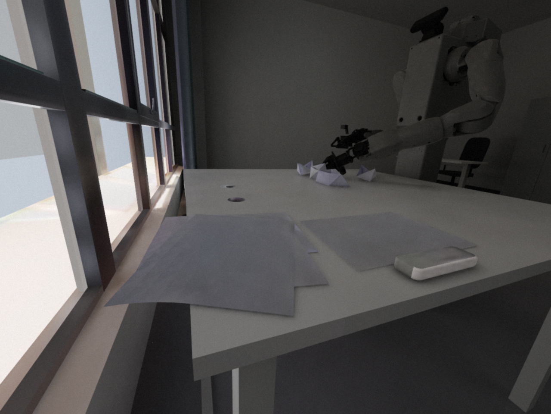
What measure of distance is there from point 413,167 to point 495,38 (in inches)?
28.67

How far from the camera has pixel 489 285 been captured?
33.4 cm

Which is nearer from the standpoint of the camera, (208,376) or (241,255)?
(208,376)

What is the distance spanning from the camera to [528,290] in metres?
1.526

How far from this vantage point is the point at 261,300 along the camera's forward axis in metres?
0.253

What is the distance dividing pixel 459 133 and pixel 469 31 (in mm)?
659

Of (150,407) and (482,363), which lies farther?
(482,363)

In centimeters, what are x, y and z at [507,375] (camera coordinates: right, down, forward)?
(97.1, 70.4, 94.3)

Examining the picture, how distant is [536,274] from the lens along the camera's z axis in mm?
385

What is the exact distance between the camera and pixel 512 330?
117.8 centimetres

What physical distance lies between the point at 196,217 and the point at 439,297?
0.449m

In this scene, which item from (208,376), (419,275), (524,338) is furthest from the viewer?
(524,338)

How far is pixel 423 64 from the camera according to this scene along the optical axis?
46.86 inches

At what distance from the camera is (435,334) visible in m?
1.134

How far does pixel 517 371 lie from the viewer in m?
0.964

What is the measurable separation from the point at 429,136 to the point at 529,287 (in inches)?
61.17

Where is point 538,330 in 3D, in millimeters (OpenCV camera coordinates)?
(1384, 652, 1186)
